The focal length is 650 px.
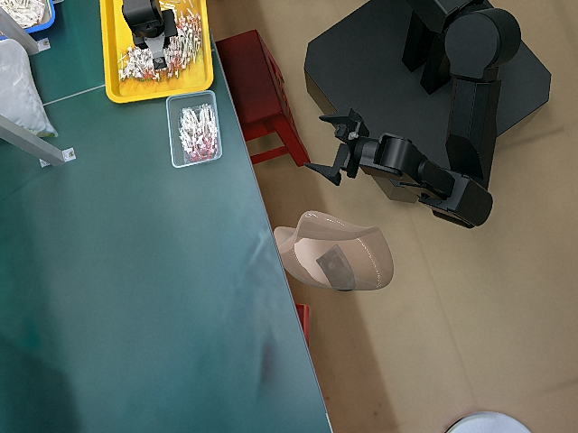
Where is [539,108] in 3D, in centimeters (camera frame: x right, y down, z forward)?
(79.0, -34.0, 205.9)

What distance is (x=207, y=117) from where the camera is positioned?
1557 millimetres

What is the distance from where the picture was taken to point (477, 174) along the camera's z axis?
1.457 m

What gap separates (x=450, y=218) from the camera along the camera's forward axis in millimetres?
1480

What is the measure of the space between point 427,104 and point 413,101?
1.79 inches

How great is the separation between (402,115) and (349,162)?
2.797ft

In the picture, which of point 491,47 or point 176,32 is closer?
point 491,47

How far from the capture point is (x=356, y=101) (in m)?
2.069

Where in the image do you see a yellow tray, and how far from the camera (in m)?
(112, 35), 1.617 m

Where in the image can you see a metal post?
(13, 136)

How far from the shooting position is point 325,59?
2.102 m

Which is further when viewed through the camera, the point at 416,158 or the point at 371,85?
the point at 371,85

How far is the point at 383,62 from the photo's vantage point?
2.085m

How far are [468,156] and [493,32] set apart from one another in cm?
27.8

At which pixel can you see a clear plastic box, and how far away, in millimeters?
(179, 104), 1557 millimeters

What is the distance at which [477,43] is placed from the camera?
4.247 feet

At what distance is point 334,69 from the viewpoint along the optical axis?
209.3 cm

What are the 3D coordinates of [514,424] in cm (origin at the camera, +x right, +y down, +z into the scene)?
(71.0, 65.6, 206.0)

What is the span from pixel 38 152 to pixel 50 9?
0.376 metres

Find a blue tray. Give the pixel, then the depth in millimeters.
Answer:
(51, 12), 1583 millimeters

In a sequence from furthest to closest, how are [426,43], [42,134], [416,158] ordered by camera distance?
[426,43] → [42,134] → [416,158]
